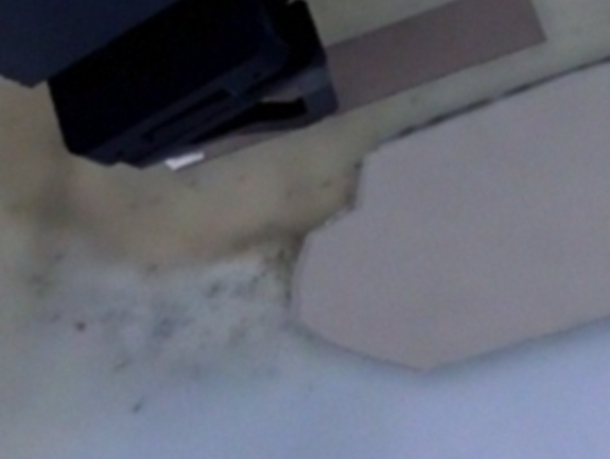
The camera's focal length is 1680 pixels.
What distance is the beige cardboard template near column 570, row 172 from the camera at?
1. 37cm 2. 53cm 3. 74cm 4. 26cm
2
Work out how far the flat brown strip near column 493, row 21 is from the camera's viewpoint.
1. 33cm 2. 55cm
2
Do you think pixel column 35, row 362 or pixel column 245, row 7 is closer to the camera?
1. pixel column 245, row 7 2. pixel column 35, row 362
1
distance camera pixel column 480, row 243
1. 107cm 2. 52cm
2
